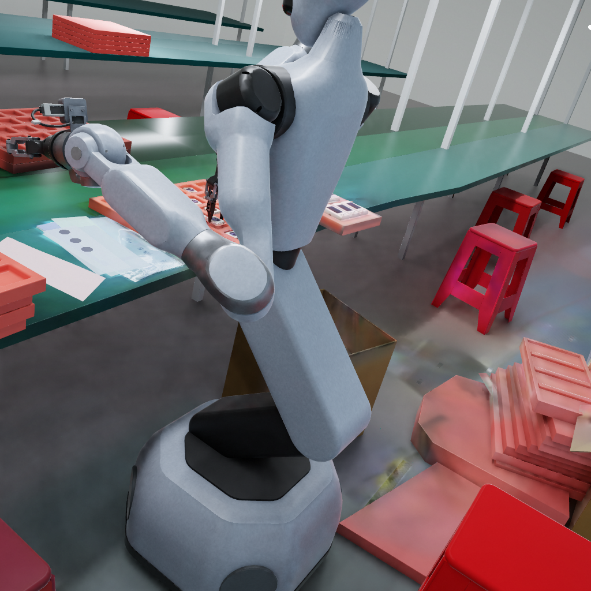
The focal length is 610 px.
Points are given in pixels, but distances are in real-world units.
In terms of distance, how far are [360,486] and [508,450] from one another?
544 millimetres

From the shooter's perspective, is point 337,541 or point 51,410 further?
point 51,410

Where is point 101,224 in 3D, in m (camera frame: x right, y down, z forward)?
(-0.491, -0.179, 1.545)

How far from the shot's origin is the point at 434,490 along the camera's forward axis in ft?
6.682

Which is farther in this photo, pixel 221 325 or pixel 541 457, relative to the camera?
pixel 221 325

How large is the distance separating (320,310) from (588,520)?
4.113 feet

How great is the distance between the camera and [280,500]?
1.491 metres

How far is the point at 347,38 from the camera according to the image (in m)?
1.133

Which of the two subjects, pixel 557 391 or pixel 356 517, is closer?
pixel 356 517

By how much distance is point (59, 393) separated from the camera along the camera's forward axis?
6.817 ft

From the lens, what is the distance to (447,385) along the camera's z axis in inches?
100.36

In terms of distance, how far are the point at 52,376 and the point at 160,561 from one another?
918 mm

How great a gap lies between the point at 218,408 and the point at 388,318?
1755 mm

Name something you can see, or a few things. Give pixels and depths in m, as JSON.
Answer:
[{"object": "piled tray", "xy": [560, 453], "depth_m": 2.014}, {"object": "red stool", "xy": [509, 246], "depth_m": 3.134}]

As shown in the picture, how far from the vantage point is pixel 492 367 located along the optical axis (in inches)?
117.19

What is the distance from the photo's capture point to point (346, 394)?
4.561ft

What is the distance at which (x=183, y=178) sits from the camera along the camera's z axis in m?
2.023

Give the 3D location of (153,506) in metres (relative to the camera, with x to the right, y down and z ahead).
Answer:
(-0.343, 0.511, 1.477)
